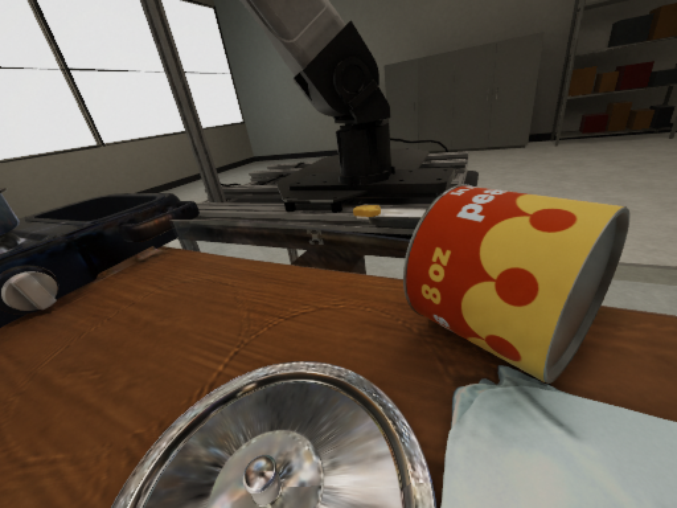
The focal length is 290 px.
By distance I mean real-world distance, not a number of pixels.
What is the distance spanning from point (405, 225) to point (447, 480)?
224mm

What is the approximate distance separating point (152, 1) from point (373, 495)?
577 millimetres

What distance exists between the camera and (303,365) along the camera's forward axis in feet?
0.429

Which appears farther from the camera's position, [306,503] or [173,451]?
[173,451]

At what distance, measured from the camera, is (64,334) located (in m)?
0.187

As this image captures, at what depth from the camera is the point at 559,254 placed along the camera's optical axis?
0.277ft

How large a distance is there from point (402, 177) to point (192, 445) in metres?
0.305

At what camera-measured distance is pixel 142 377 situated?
144 mm

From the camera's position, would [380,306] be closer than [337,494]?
No

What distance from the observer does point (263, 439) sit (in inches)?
4.06

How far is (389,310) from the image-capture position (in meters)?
0.163

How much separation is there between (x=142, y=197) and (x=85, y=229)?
0.336 ft

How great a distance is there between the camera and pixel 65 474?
0.106m

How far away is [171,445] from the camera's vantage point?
4.22 inches

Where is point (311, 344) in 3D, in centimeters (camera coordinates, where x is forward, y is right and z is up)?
(14.8, -1.4, -4.6)

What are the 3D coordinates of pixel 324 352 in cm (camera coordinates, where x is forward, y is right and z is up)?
(14.2, -0.7, -4.8)
